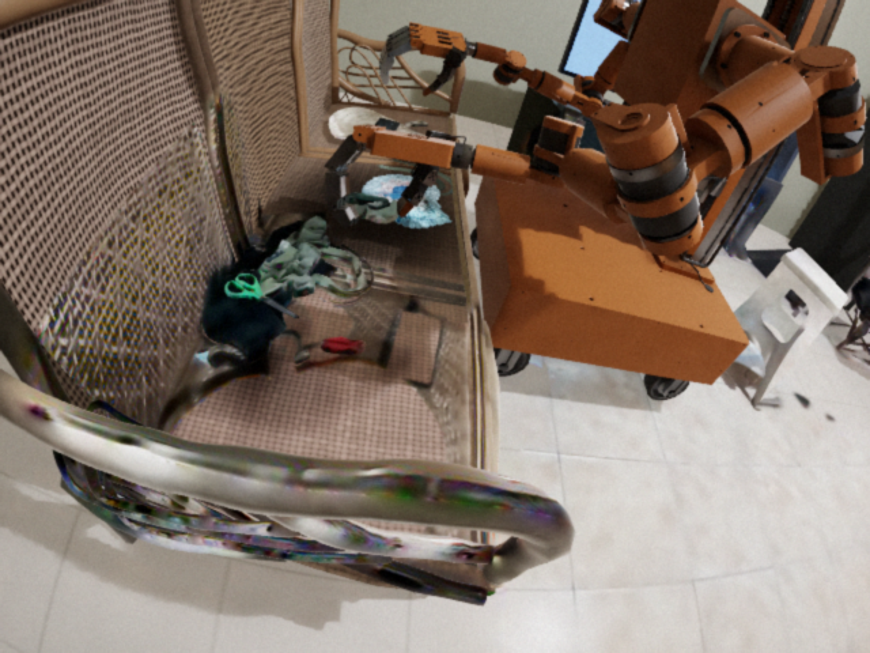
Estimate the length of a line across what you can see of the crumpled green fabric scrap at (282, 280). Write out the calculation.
Real span ≈ 9.0 cm
Endpoints: (259, 280), (315, 280)
Span in pixels = 315 - 259 = 56 px
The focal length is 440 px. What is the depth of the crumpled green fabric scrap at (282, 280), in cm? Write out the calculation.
Depth = focal length × real span / span in pixels = 440 × 9.0 / 56 = 70.7 cm
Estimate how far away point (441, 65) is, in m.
2.137
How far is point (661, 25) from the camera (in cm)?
65.5
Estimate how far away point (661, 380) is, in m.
1.029
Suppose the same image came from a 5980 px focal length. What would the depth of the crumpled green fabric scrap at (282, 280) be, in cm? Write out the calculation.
Depth = focal length × real span / span in pixels = 5980 × 9.0 / 56 = 961.1 cm
